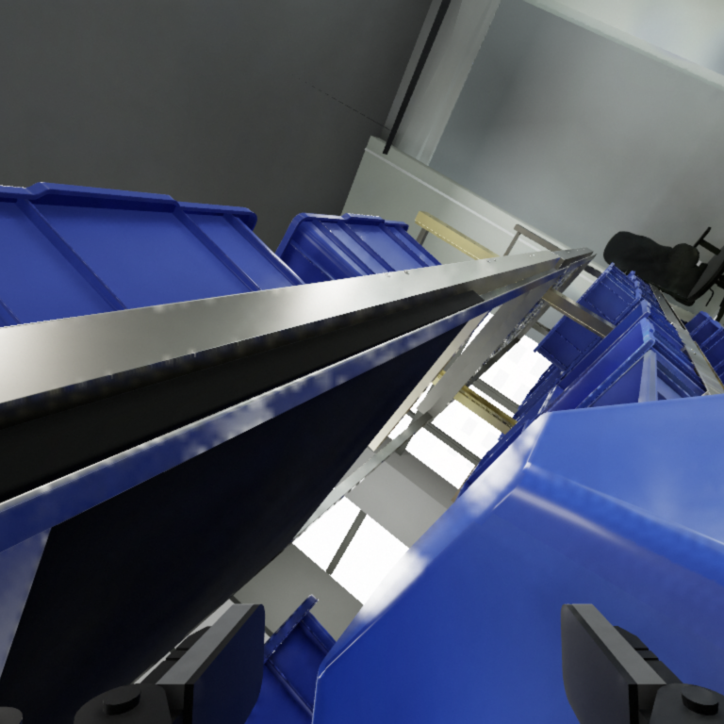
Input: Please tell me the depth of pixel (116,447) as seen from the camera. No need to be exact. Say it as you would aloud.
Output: twenty-six centimetres
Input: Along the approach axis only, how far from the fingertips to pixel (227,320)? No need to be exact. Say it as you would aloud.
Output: twenty-five centimetres
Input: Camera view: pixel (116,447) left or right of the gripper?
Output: left
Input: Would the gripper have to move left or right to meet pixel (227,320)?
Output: left
